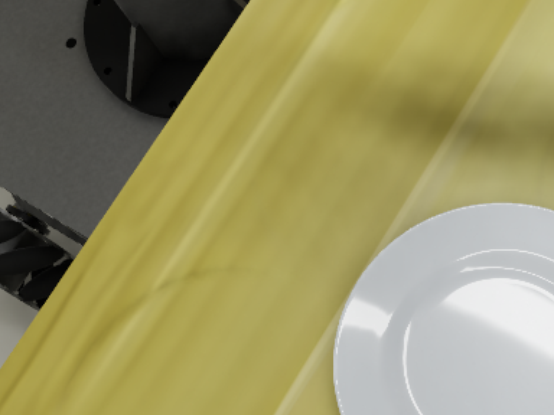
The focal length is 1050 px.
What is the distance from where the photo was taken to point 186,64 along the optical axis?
1062mm

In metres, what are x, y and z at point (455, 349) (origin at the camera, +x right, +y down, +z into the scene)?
(0.079, 0.063, 0.466)

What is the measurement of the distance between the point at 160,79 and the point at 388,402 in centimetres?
66.1

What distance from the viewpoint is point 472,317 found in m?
0.469

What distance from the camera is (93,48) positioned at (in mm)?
1100

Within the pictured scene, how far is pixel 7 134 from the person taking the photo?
110.1 centimetres

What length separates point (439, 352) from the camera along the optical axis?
46.7cm

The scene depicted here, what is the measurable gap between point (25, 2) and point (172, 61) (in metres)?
0.206

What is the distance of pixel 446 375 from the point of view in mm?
462

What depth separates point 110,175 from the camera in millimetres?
1051

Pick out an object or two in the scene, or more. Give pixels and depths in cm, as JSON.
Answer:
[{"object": "white plate", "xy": [522, 309], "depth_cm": 46.4}]

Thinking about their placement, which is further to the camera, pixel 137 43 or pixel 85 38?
pixel 85 38

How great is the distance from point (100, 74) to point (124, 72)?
0.027m

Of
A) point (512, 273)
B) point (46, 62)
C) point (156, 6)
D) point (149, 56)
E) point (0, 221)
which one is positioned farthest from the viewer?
point (0, 221)

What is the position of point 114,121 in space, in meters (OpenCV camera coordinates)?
(-0.164, -0.087, 1.072)

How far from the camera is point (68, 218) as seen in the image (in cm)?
104.5

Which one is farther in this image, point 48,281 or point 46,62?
point 48,281

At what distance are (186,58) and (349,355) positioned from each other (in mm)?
638
